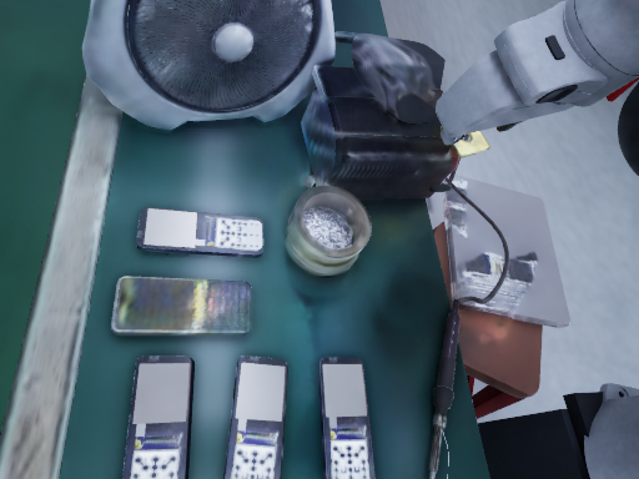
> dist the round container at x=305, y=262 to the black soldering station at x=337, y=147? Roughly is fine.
13 cm.
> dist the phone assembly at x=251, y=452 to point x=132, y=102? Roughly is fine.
37 cm.
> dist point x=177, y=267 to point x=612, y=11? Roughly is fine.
43 cm.
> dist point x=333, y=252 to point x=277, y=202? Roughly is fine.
11 cm.
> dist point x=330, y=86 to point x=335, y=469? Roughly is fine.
39 cm.
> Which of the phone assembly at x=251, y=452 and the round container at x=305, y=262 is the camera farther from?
The round container.
